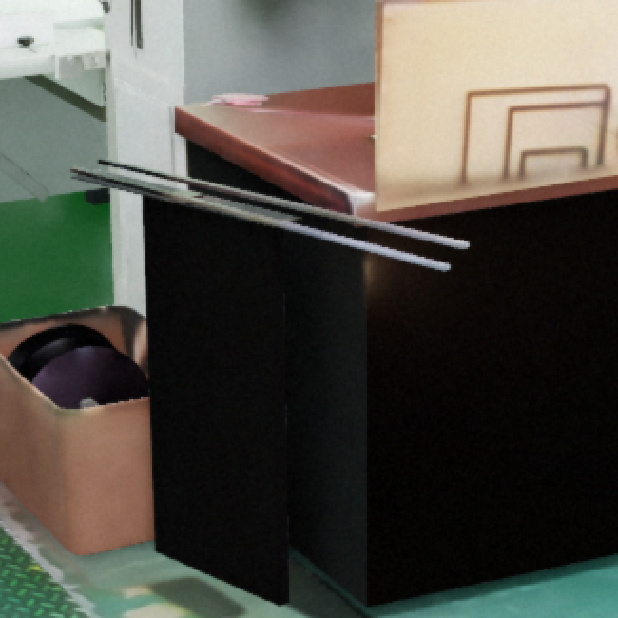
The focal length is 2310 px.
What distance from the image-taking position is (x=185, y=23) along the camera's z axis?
4.116 metres

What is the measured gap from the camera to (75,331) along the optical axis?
4.390 meters

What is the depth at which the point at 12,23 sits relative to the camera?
4.481m

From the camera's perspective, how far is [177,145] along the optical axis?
421.5 cm

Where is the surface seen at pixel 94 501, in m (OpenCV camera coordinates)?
(-0.373, 0.333, 4.009)

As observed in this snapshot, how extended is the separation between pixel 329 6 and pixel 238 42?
0.628 ft

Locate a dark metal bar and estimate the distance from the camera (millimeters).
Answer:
[181,198], 3759 millimeters

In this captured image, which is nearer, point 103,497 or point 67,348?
point 103,497

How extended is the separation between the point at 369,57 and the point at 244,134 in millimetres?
465

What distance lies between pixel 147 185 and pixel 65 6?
3.507 feet

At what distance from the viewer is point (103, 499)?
401.8cm

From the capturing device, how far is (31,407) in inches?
160.86

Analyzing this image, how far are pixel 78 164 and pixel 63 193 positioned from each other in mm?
86

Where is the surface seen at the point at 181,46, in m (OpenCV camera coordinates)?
(-0.228, -0.469, 4.130)

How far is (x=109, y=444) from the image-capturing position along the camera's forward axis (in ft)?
13.086

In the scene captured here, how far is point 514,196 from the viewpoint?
3669 millimetres

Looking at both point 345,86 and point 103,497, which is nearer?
point 103,497
